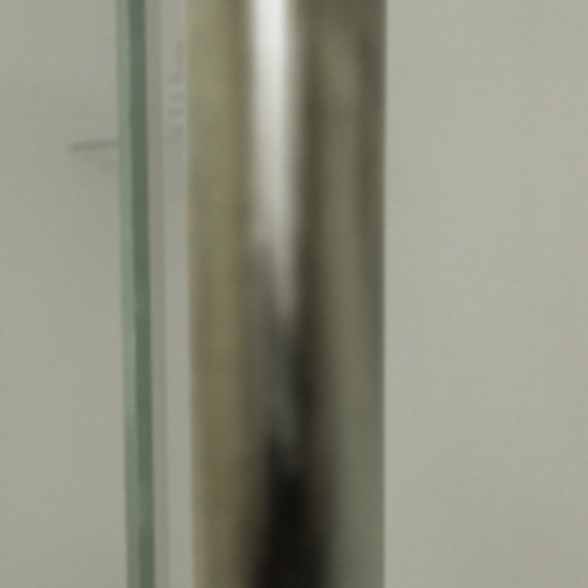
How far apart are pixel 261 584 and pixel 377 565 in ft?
0.04

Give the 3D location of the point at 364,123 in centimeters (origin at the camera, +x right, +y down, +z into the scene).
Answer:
(0.6, -1.4, 8.9)

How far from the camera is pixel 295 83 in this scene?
0.09 meters

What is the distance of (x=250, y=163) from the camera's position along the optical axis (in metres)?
0.09

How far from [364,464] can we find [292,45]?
0.118 ft

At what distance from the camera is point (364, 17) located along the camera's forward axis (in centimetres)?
8.9

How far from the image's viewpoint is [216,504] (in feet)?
0.29

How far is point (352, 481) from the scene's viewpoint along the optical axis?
0.09 m

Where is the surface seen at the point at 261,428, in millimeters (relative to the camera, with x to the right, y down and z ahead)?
(-3, 12, 86)

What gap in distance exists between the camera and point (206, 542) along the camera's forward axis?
0.09 meters

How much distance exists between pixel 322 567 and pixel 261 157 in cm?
3.5

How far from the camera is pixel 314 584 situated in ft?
0.28

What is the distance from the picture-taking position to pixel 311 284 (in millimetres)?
86

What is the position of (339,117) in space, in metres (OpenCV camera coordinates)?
(0.004, -0.015, 0.087)

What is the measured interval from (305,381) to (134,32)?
116mm

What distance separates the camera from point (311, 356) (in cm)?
8.6

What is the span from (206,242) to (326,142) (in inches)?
0.53
